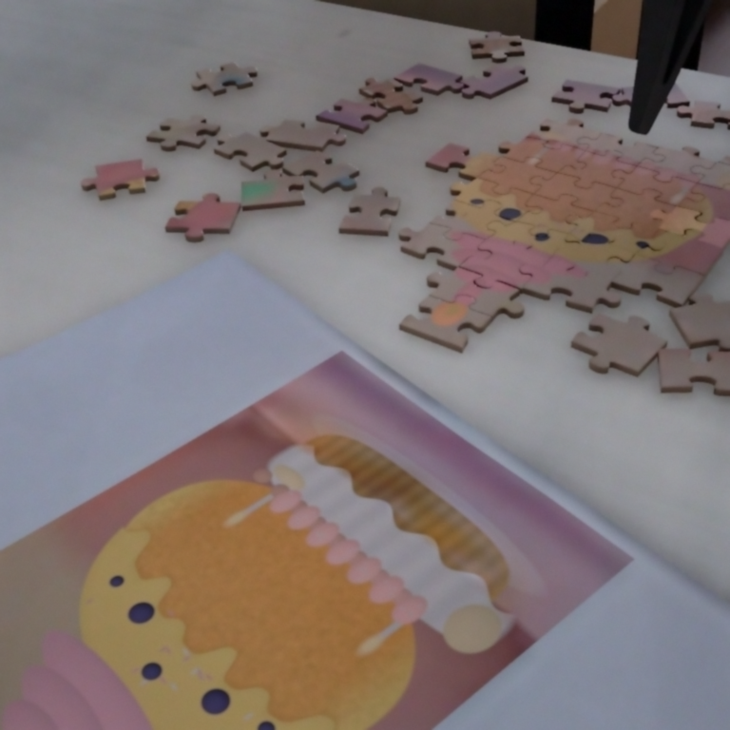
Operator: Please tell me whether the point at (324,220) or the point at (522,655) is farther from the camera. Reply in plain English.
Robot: Ranking the point at (324,220) and the point at (522,655) by depth, the farther comes out as the point at (324,220).
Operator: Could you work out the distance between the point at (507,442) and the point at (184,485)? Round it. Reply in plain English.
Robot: The real-world distance between the point at (507,442) and the point at (184,485) is approximately 8 centimetres.
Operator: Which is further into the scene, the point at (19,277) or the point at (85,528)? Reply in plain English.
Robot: Between the point at (19,277) and the point at (85,528), the more distant from the lens is the point at (19,277).
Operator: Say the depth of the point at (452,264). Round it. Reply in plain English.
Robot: From where the picture was taken, the point at (452,264) is about 32 centimetres away.
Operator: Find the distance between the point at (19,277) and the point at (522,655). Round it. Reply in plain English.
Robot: The segment joining the point at (19,277) and the point at (522,655) has a length of 19 centimetres.
